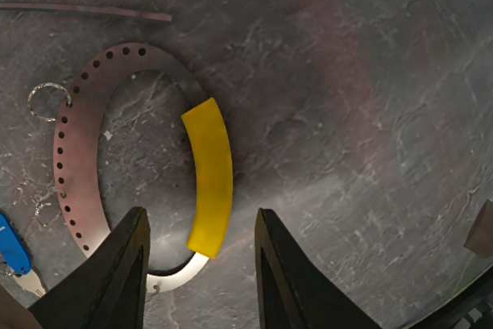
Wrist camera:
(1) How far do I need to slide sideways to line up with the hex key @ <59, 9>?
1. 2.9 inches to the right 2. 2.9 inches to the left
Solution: 2.
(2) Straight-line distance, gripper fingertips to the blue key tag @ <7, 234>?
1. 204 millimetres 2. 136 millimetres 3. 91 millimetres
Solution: 2.
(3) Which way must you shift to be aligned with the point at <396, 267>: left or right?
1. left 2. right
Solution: 2.
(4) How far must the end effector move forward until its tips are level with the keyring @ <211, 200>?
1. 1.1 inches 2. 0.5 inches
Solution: 1.
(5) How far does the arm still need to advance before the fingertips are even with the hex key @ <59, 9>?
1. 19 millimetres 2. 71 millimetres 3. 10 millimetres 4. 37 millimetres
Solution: 2.
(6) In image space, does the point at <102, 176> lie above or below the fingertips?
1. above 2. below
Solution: 1.
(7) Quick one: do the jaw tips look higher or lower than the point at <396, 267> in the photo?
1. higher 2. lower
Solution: 1.
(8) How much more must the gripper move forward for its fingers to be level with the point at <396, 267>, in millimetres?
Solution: 7 millimetres
